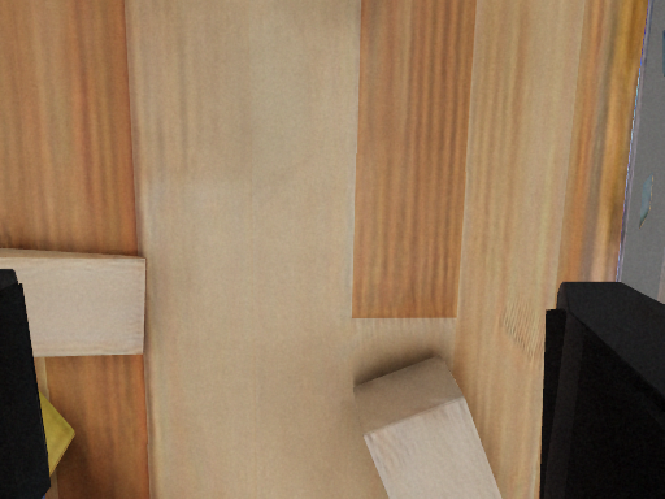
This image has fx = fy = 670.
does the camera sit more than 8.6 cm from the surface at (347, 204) yes
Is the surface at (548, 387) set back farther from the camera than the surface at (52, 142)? no
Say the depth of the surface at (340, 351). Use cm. 20.2 cm
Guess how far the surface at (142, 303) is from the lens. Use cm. 19.1 cm
